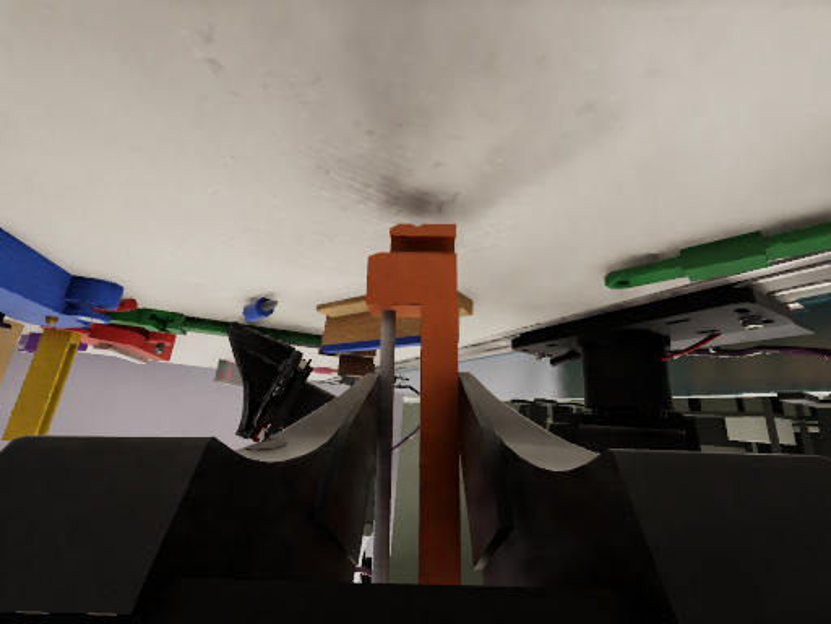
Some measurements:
### What lateral correction lines the TCP up with the pin near (258, 309)?
136 millimetres to the left

### How far is the pin near (258, 309) from where the picture was taken?
Approximately 301 millimetres

### Are my fingertips within 200 millimetres of the blue angular plate near (64, 293)? Reply YES or NO.
NO

### Which way, and how far, should the hand shift sideways to be centered on the yellow slotted post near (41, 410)?
345 millimetres to the left

